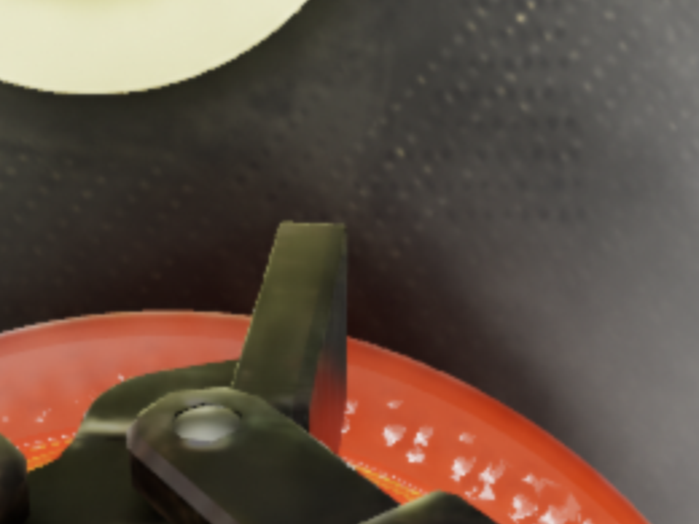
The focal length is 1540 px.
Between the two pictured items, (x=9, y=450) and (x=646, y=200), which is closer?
(x=9, y=450)

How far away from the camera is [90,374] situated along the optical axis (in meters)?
0.211

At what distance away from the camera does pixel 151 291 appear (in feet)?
0.861

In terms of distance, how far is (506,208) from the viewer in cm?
25.5

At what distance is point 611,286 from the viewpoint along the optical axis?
0.256 meters

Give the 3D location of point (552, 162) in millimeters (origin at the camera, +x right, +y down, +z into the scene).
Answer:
(34, -16, 254)

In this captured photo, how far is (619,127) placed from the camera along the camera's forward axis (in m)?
0.252

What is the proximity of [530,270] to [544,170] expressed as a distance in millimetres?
17

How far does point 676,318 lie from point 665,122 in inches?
1.30

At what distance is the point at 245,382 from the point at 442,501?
0.031 m

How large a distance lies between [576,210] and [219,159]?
0.196 ft

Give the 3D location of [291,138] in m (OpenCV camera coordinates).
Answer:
(-0.009, -0.020, 0.256)

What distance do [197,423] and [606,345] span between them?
15.3cm

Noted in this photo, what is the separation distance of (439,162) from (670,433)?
0.200ft

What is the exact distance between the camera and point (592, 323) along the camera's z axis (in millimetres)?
257

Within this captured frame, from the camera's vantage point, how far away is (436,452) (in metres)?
0.208

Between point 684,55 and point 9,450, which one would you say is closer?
point 9,450

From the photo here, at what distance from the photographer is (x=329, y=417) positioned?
14.2cm

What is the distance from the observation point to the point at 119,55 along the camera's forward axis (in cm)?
24.9

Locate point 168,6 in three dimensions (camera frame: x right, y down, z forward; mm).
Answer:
(-28, -40, 248)
